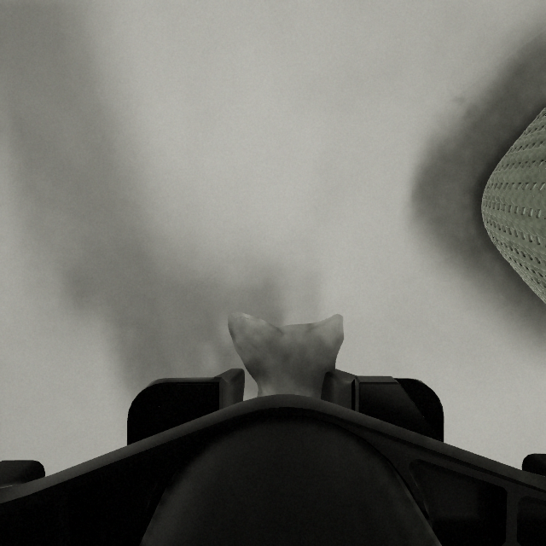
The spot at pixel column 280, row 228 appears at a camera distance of 197 mm.
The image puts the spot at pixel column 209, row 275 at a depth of 203 mm.
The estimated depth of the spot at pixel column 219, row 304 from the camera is 209 mm.
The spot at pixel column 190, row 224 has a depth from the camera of 193 mm.
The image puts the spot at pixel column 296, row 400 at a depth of 71 mm.
